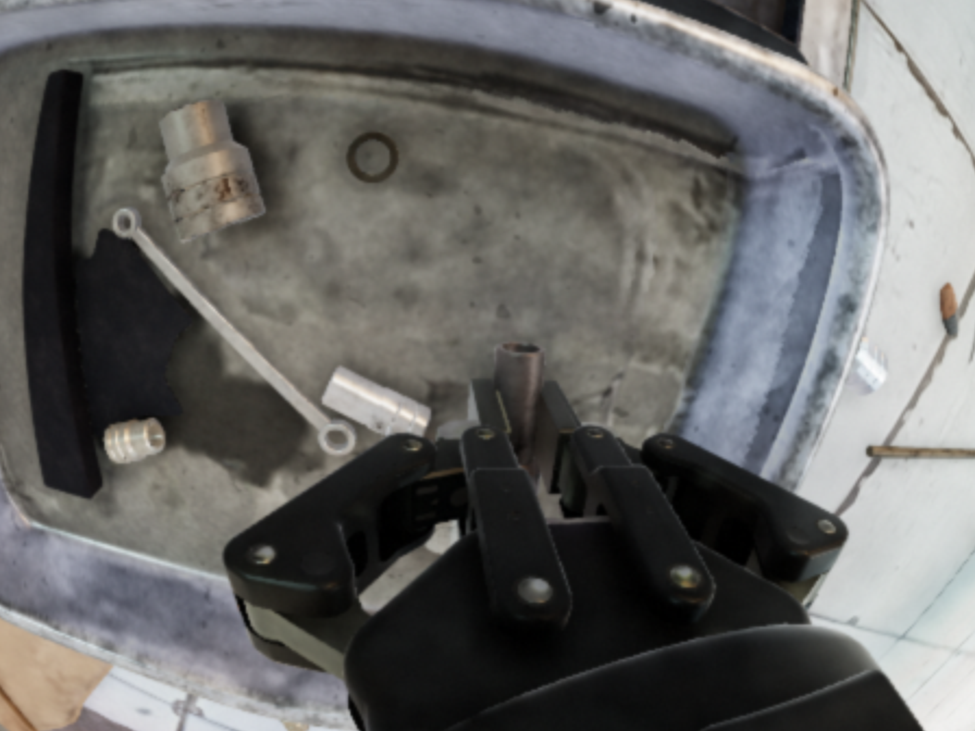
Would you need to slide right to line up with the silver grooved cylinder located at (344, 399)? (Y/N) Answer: N
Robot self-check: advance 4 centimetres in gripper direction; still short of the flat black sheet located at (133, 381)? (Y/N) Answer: N
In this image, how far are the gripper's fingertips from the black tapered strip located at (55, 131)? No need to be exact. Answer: Estimated at 20 centimetres.
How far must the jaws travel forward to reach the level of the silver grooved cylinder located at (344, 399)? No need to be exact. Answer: Close to 1 centimetre.
